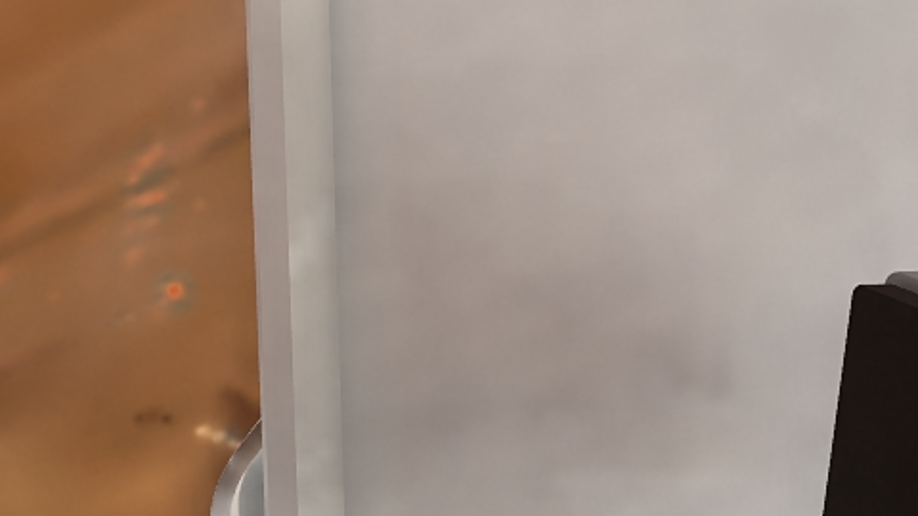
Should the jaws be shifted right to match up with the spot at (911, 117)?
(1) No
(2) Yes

2

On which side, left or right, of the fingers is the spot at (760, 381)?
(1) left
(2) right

2

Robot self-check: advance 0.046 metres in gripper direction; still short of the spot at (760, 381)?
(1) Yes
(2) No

2

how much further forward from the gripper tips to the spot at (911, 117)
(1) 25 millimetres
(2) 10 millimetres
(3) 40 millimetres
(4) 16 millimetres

3

